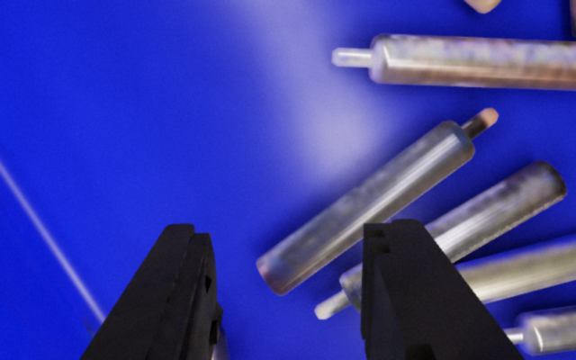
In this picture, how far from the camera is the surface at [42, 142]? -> Roughly 11.9 centimetres from the viewpoint.
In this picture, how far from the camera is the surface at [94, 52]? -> Roughly 11.6 centimetres from the viewpoint.
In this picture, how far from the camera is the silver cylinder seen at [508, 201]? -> Roughly 11.9 centimetres from the viewpoint.
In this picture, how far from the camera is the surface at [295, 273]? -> Roughly 11.9 centimetres from the viewpoint.
